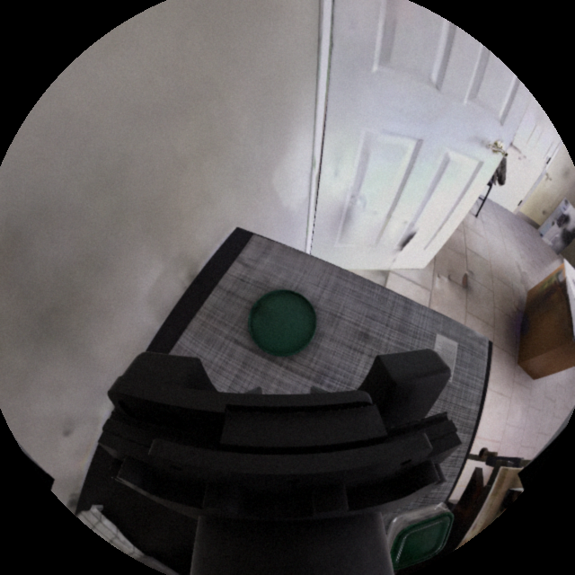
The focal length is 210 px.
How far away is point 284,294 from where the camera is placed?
0.29m

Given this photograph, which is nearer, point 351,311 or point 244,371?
point 244,371

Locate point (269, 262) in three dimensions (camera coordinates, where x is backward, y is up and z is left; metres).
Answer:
(-0.314, 0.036, 0.027)

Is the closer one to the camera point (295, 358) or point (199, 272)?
point (295, 358)

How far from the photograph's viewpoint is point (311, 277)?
0.30 meters

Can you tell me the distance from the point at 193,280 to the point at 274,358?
169 mm

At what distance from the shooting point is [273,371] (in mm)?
242

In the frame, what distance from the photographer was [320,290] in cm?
29.2

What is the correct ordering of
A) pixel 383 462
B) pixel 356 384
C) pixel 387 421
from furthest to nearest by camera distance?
pixel 356 384 > pixel 387 421 > pixel 383 462

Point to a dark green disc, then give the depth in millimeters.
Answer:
(278, 312), 275 millimeters

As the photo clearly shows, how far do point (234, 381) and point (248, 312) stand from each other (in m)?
0.09

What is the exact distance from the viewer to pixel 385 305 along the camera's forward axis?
280mm

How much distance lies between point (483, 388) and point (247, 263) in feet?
1.40

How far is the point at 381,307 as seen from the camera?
27.8 centimetres

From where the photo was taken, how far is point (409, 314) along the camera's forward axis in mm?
272

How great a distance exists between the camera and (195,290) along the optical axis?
297 millimetres

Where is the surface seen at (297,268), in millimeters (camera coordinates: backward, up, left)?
(-309, 28, -15)

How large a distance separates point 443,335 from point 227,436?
13.05 inches
